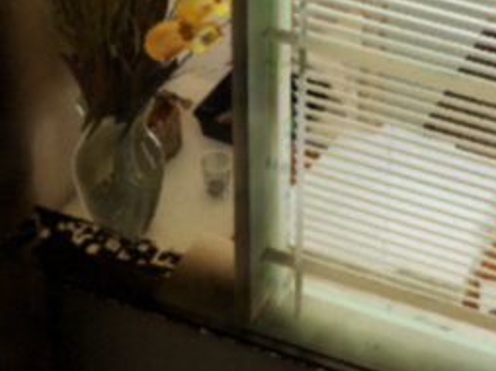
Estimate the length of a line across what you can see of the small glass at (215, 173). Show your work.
True size ≈ 7.4 cm
Edge pixels: (215, 150), (215, 199)
Apparent size = 199 - 150 = 49 px
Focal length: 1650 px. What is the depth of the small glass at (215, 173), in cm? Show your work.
Distance = focal length × true size / apparent size = 1650 × 7.4 / 49 = 249.2 cm
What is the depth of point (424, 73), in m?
1.881
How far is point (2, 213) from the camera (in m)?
2.300
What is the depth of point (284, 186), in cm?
210.9
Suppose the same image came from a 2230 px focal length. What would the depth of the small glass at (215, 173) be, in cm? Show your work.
Distance = focal length × true size / apparent size = 2230 × 7.4 / 49 = 336.8 cm
